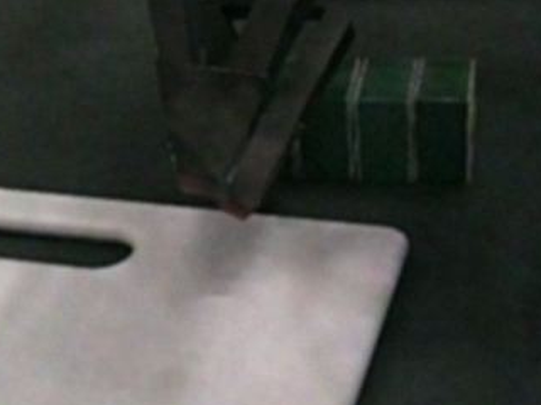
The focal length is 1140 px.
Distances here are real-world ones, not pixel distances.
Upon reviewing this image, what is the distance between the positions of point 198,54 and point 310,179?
14.4 cm

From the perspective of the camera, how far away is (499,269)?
397mm

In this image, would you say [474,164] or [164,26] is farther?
[474,164]

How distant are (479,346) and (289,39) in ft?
0.40

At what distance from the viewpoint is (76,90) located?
0.54 metres

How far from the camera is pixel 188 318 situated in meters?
0.38

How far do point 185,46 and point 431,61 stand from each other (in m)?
0.17

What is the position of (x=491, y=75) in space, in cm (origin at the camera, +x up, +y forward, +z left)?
(5.8, 51.8, -10.1)

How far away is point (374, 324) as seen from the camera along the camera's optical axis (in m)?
0.36

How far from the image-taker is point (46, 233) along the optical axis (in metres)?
0.43

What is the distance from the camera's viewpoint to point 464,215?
16.77 inches

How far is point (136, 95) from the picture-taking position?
531mm

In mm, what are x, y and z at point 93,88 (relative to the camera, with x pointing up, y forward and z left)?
(54, 540, 83)

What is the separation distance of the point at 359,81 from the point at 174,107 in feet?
0.54

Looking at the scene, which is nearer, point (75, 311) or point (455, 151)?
point (75, 311)

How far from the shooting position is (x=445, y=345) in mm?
366

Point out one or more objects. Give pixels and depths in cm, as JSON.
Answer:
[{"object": "green sushi slice", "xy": [386, 107], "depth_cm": 42.8}]

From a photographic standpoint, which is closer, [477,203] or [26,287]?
[26,287]
